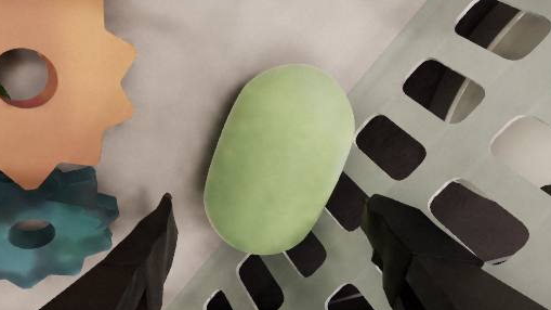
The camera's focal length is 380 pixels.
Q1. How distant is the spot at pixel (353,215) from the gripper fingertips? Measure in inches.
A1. About 4.9 in.

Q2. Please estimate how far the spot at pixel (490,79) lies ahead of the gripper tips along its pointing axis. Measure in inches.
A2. About 1.3 in.

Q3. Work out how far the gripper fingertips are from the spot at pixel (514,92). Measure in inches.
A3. About 3.2 in.

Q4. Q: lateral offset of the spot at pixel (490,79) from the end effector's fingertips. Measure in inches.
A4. 2.8 in to the right.

